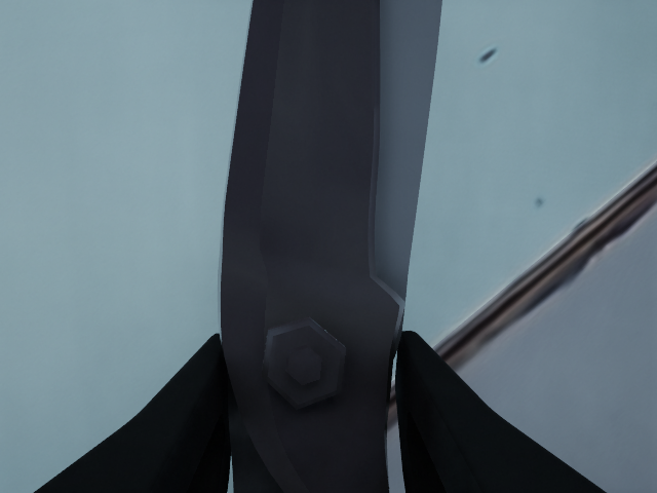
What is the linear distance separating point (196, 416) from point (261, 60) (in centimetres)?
5.5

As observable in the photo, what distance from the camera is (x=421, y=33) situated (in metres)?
0.105

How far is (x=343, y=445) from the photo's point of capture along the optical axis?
4.02 inches

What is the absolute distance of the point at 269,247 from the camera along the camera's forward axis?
10.0 centimetres

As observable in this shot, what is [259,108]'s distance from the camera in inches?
3.83

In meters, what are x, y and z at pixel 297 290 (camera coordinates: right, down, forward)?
(-0.005, 0.007, 0.100)

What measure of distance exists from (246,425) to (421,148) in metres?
0.055

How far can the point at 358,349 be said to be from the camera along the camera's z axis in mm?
103

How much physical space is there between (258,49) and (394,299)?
0.153 ft

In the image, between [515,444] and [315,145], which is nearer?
[515,444]

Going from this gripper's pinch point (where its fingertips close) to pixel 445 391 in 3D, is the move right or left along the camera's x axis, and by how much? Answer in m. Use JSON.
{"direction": "right", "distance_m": 0.019}

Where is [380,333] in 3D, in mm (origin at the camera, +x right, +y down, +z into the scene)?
(9, 15, 103)

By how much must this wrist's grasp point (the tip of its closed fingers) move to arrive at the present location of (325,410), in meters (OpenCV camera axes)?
(0.002, 0.006, -0.016)

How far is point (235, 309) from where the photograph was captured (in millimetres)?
100

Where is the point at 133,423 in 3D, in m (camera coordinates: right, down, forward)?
(-0.025, 0.023, 0.078)

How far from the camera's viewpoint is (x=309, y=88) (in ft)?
0.325

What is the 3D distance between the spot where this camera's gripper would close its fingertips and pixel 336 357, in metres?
0.020

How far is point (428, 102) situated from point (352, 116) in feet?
0.048

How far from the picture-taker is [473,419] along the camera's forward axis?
0.259ft

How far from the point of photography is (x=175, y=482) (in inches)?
2.92

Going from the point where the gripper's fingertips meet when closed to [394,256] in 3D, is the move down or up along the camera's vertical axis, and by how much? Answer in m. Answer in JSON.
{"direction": "up", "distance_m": 0.019}

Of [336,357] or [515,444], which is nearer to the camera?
[515,444]

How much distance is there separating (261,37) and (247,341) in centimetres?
4.9
